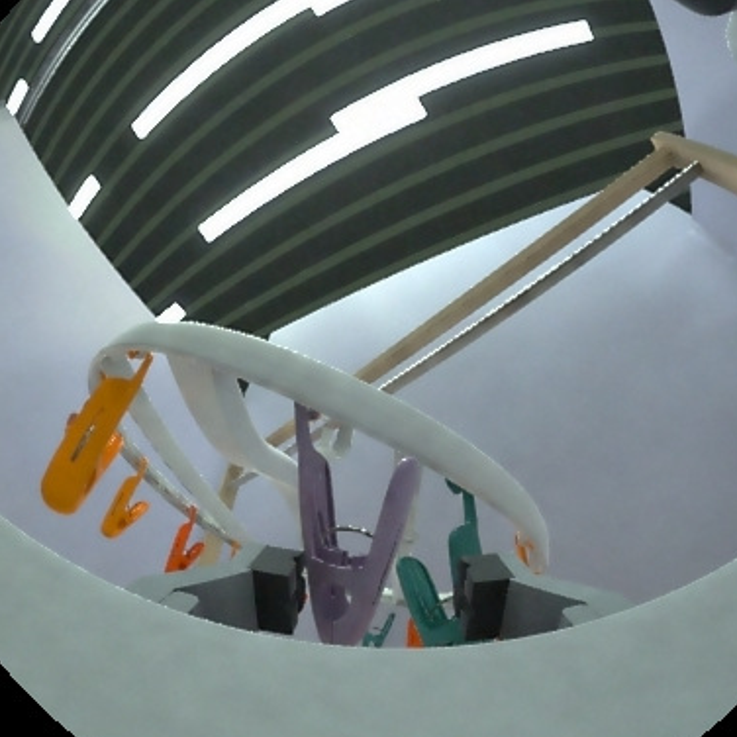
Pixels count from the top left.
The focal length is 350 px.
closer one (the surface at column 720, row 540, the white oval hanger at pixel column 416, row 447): The white oval hanger at pixel column 416, row 447.
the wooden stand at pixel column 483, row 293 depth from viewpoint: 236 millimeters.
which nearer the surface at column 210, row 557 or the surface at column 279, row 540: The surface at column 210, row 557.
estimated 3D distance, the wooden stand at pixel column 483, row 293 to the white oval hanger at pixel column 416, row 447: 171 millimeters.
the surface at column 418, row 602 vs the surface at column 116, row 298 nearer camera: The surface at column 418, row 602.
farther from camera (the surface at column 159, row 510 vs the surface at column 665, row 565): The surface at column 159, row 510.
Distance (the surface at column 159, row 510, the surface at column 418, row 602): 660 millimeters.
